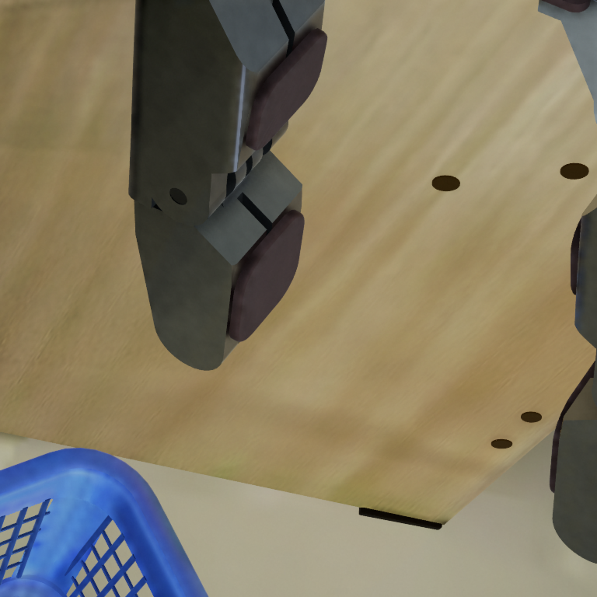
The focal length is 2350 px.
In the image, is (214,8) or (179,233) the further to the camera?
(179,233)

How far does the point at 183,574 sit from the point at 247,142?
1.706ft

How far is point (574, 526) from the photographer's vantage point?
55.7 centimetres

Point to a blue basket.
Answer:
(90,475)

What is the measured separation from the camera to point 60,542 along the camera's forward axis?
108.0 cm

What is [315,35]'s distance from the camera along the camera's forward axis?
21.04 inches

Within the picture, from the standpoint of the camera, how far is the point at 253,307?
0.583m

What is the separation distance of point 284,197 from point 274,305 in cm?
3.3

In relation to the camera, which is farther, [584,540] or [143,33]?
[584,540]

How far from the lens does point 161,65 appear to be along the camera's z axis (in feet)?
1.730

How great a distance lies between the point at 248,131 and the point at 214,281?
5.3 centimetres

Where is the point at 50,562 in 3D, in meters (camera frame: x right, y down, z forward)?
(-0.115, 0.122, 1.091)

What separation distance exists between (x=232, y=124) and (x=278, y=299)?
0.083m

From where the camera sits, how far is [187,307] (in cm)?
58.4

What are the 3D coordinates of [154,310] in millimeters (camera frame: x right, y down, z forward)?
(-36, 3, 592)

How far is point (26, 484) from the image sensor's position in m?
1.024

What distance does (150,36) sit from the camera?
52.3 centimetres

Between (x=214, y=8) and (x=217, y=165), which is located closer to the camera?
(x=214, y=8)
